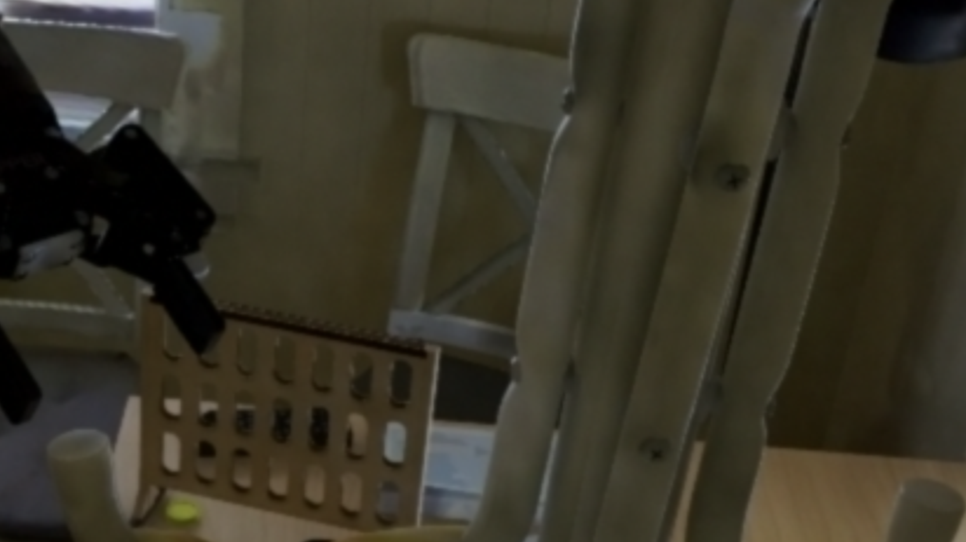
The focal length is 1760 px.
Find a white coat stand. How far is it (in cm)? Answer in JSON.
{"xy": [718, 66], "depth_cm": 41.5}
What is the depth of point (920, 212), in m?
2.285
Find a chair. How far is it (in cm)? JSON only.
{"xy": [538, 90], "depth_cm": 230.0}
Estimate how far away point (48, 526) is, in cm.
205.9
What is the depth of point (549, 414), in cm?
49.4
